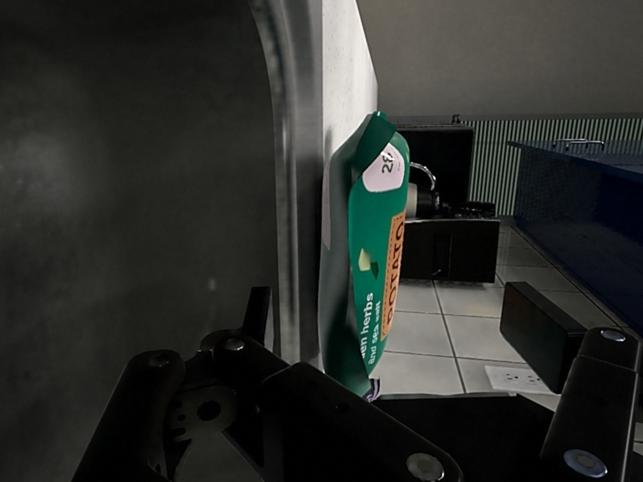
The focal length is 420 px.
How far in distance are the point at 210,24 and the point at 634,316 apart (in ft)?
3.94

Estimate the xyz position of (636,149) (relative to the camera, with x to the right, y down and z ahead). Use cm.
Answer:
(101.4, -29.8, 143.1)

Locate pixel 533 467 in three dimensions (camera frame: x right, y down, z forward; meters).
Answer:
(0.037, 0.039, 0.077)

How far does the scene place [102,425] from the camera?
81 millimetres

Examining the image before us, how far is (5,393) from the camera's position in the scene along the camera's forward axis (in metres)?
0.18

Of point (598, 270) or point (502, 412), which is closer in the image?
point (502, 412)

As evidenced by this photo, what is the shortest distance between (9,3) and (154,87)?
58 mm

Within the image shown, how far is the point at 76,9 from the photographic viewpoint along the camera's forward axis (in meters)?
0.14

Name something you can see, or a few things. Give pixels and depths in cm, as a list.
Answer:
- cupboard door [593,161]: 113.4 cm
- black coffee maker [463,238]: 121.7 cm

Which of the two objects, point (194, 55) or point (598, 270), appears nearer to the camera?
point (194, 55)

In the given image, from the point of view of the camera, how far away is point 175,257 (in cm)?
20.7

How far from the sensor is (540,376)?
0.14 metres

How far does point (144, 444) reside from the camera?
77 millimetres

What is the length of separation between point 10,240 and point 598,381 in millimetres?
215

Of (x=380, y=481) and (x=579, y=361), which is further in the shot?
(x=579, y=361)

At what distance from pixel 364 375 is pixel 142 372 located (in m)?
0.10

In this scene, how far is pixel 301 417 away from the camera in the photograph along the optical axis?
0.269ft

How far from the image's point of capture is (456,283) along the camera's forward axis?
1.31 meters
